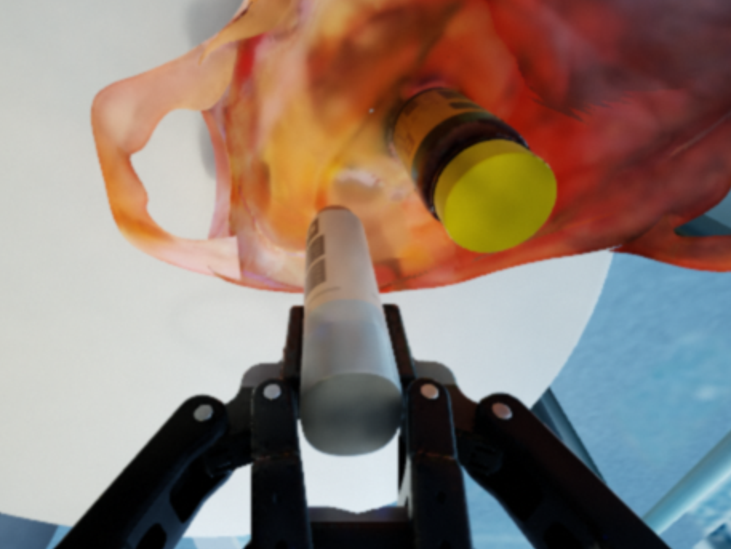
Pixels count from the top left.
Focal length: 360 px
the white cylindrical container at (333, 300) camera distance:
122mm.
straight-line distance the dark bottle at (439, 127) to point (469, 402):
110mm.
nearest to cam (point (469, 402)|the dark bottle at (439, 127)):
Point (469, 402).
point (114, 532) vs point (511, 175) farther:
Point (511, 175).
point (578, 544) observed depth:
97mm.
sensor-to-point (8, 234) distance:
234mm.
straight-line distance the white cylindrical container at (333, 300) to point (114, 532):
80mm.
